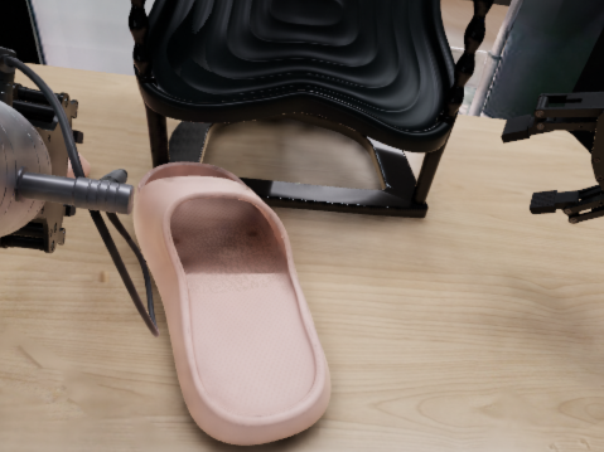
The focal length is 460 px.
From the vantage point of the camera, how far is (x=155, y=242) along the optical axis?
0.315 metres

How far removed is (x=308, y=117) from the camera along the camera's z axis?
23.18 inches

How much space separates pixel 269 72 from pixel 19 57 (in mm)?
1388

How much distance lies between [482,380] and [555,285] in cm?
14.5

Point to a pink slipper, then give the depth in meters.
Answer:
[245,338], 0.283 meters

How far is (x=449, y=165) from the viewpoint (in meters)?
0.550

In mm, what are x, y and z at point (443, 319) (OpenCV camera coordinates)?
(110, 73, 346)

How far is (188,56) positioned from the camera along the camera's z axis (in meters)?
0.413

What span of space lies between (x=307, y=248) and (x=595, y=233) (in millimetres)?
312

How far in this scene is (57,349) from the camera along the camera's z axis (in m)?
0.293

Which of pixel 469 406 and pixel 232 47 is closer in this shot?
pixel 469 406

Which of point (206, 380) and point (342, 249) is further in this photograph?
point (342, 249)

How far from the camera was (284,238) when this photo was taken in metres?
0.322

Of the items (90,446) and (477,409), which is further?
(477,409)

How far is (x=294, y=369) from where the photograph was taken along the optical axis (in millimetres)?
269

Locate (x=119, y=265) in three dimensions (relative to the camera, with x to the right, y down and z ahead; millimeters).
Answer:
(-70, 15, 178)

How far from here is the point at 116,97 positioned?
0.596 metres

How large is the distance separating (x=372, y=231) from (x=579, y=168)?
346 millimetres
